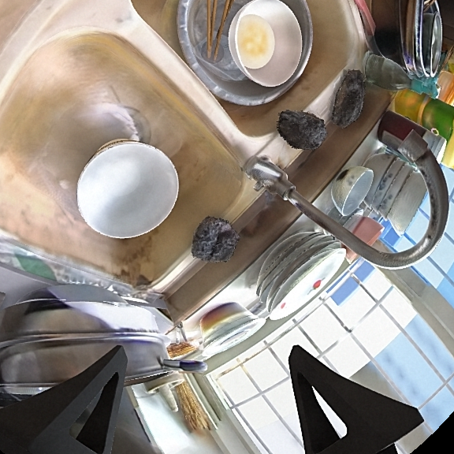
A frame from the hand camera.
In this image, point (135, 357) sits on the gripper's left.
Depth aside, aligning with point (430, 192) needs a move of 17.7 cm to the right and 8.2 cm up.
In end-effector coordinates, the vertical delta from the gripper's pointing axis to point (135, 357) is 16.5 cm down.
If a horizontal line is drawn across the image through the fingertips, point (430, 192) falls above it.
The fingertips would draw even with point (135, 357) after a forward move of 11.3 cm.
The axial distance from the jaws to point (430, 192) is 3.7 cm.
